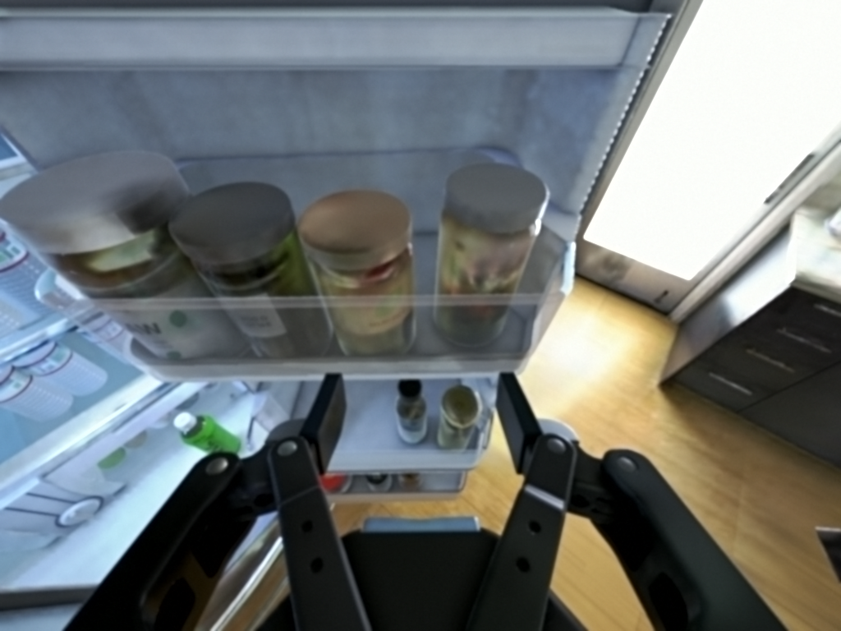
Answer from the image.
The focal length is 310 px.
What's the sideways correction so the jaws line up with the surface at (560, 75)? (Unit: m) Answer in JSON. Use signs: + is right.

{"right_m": 0.097}

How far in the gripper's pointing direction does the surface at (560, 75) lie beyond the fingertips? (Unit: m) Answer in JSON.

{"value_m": 0.144}

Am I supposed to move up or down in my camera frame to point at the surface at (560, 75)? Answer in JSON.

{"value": "up"}

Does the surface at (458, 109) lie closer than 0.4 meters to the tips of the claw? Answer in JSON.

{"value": true}

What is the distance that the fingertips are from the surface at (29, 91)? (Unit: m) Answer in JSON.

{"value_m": 0.293}

